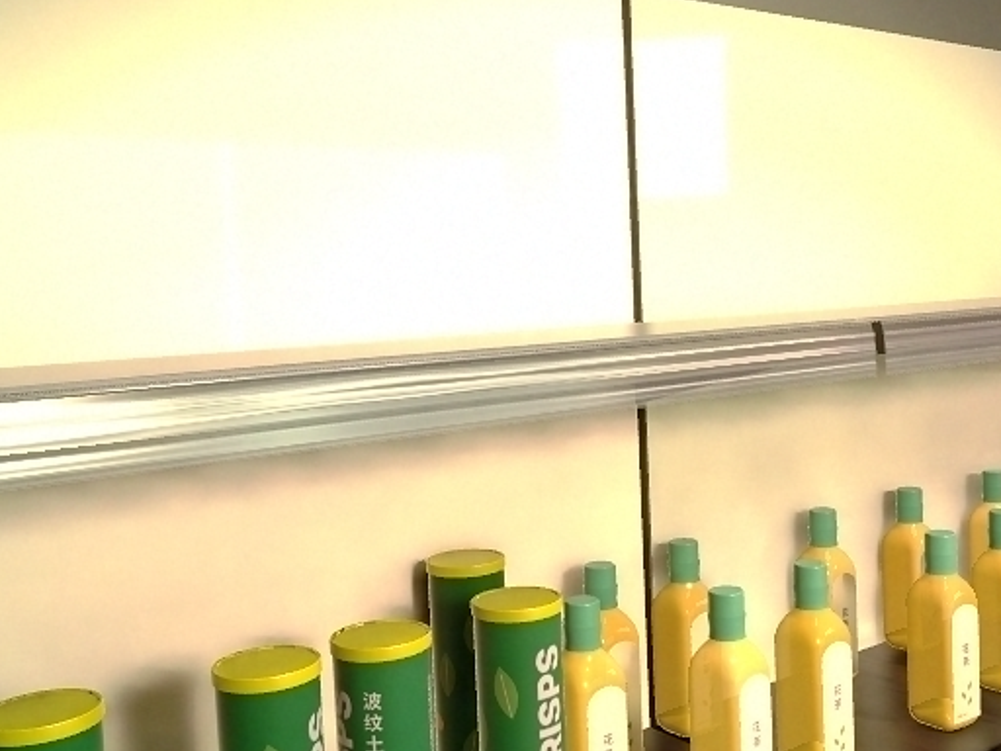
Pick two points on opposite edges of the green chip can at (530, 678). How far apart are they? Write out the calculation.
True size: about 6.5 cm
Opposite edges: (477, 680), (563, 677)
Size in pixels = sqrt((563 - 477)^2 + (680 - 677)^2) = 86 px
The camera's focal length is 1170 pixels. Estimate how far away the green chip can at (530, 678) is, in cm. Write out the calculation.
Distance from the camera = focal length * true size / size in pixels = 1170 * 6.5 / 86 = 88.4 cm
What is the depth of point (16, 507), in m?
0.85
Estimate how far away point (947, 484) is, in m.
1.57
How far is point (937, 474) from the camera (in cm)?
155.8
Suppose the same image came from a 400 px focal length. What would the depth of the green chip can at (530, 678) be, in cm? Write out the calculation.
Distance from the camera = focal length * true size / size in pixels = 400 * 6.5 / 86 = 30.2 cm
